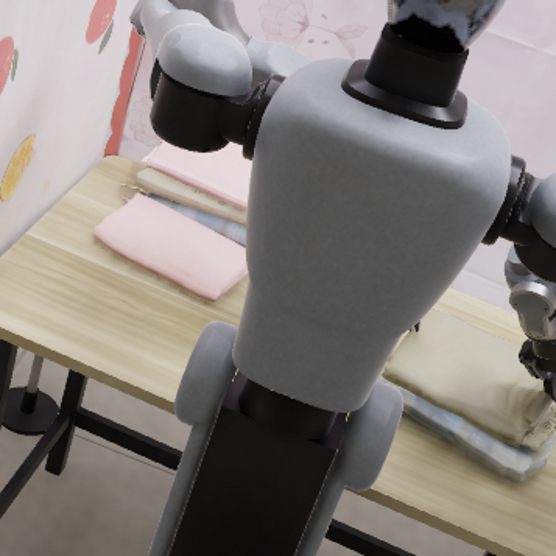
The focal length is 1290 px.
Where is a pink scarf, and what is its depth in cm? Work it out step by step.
Position in the image: (200, 265)
Opposite edges: (110, 214), (239, 280)
Size in pixels = sqrt((239 - 110)**2 + (280 - 214)**2) = 145 px
Actual size ~ 24.6 cm
Distance = focal length * actual size / size in pixels = 1290 * 24.6 / 145 = 218.9 cm
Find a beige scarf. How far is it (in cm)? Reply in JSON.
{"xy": [184, 197], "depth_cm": 221.2}
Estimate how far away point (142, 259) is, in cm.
210.3
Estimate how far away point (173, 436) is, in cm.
293.7
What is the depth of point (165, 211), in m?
2.216
